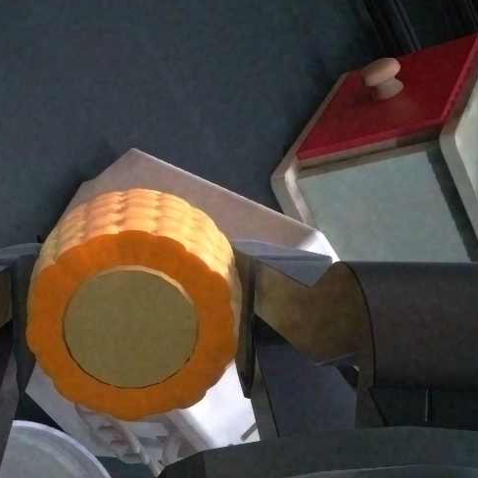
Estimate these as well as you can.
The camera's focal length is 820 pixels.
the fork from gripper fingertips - 8.5cm.
